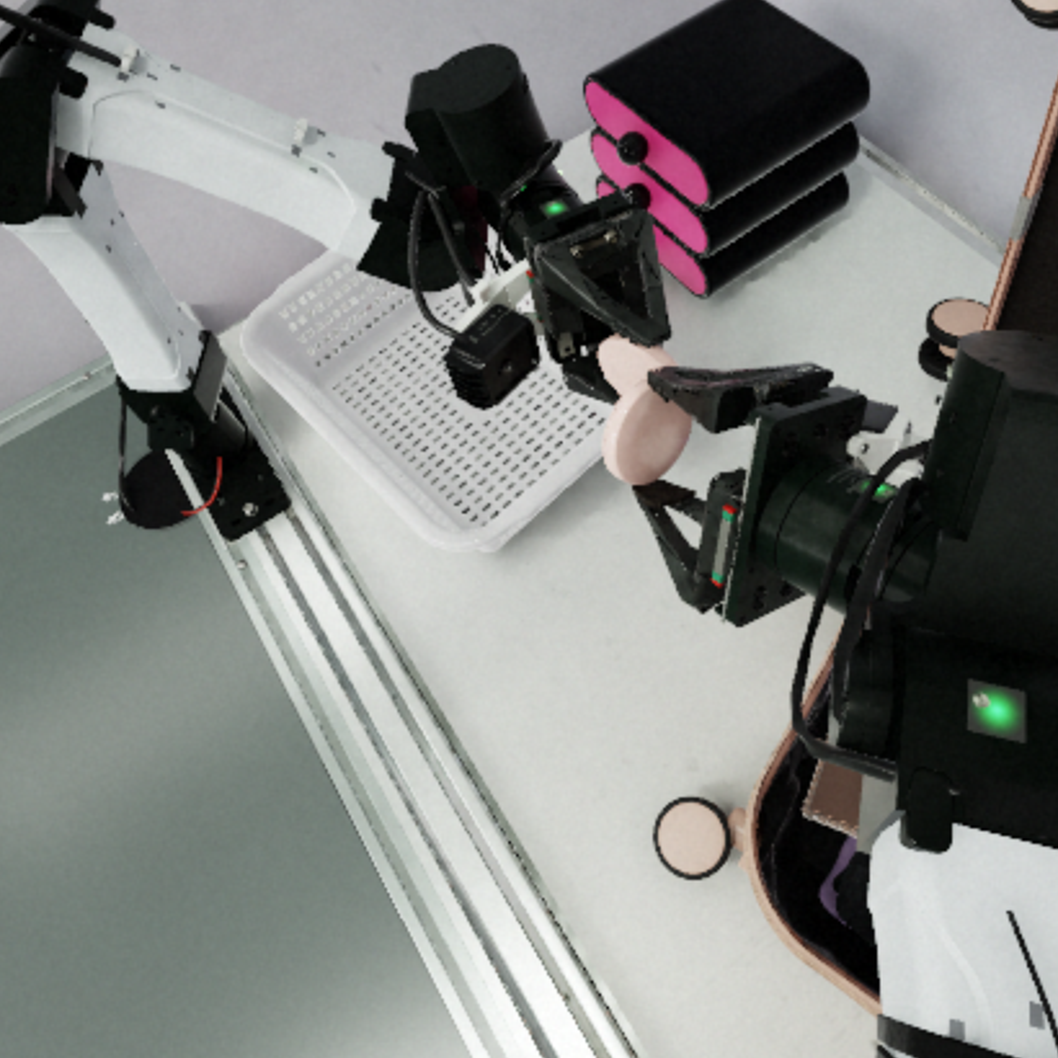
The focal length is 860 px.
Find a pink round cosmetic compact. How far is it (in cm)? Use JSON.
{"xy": [636, 427], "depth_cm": 42.9}
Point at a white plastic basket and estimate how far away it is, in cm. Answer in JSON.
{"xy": [308, 401], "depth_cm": 77.0}
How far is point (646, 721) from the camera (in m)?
0.70
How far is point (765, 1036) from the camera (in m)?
0.59
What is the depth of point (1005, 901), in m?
0.21
